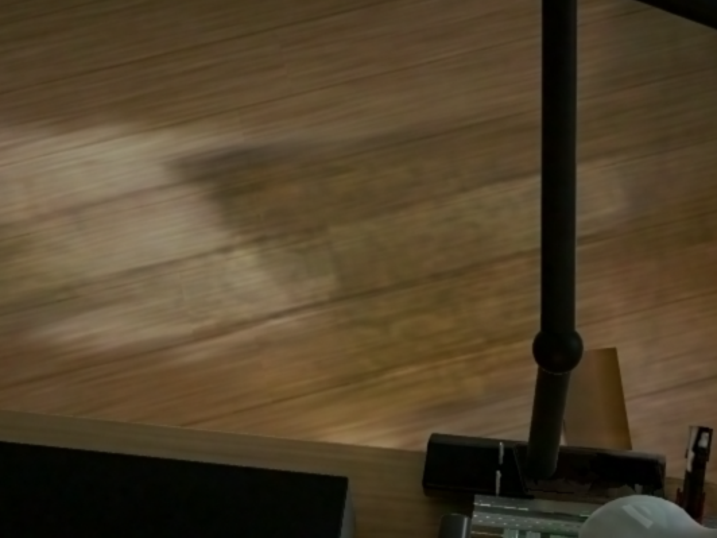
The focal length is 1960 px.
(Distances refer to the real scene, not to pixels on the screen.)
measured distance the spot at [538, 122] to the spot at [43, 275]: 0.8 metres
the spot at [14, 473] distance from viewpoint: 2.0 metres
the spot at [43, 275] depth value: 3.1 metres
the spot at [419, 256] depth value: 3.1 metres
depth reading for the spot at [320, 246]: 3.1 metres
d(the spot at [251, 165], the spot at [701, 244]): 0.7 metres
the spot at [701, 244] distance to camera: 3.1 metres
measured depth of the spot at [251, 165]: 3.2 metres
